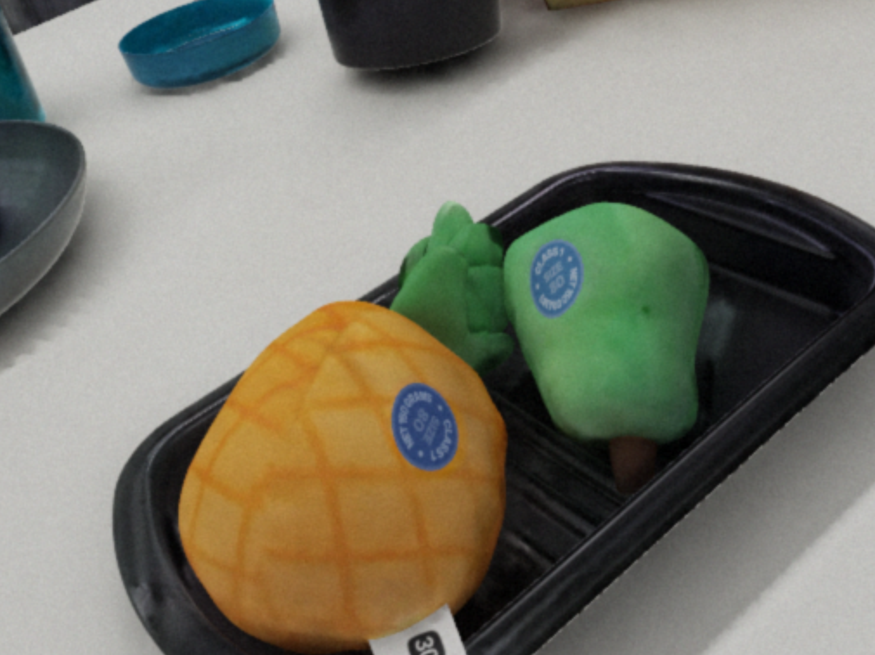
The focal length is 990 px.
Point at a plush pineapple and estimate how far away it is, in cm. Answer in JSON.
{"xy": [375, 465], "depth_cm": 23.3}
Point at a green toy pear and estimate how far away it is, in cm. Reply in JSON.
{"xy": [624, 267], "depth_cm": 29.4}
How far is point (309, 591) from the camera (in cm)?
22.6
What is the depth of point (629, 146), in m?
0.463
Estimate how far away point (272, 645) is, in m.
0.250
